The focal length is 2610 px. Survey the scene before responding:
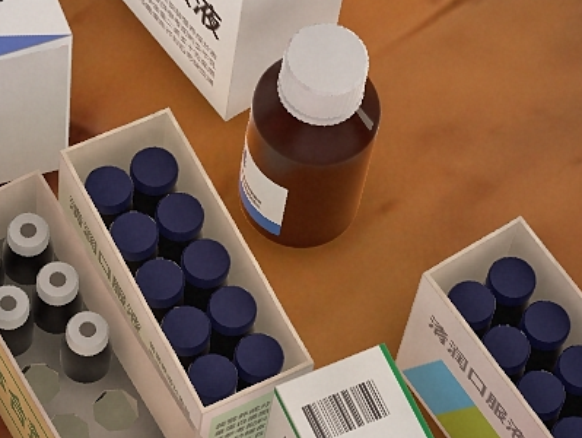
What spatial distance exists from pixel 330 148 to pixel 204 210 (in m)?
0.046

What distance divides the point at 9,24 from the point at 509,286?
182mm

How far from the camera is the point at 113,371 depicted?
2.805ft

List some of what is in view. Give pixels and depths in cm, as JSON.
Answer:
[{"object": "brown bottle", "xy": [314, 193], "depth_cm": 86.9}]

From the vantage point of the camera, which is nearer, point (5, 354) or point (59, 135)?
point (5, 354)

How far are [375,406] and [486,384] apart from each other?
47 mm

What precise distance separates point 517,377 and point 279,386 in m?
0.086

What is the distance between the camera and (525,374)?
2.709 ft

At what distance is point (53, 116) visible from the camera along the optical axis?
2.880ft

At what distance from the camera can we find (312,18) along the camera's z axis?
902 mm

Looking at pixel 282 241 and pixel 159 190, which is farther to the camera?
pixel 282 241

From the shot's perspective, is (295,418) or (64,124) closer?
(295,418)

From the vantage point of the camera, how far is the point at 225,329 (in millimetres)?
824

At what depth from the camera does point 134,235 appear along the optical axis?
835mm

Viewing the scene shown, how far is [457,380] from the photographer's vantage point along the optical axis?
0.848 m

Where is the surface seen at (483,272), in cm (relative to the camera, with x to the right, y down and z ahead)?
(6.4, 1.8, 86.1)

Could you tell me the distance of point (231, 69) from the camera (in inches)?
35.37

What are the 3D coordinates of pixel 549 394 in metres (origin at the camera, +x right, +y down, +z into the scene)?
(0.081, 0.055, 0.823)
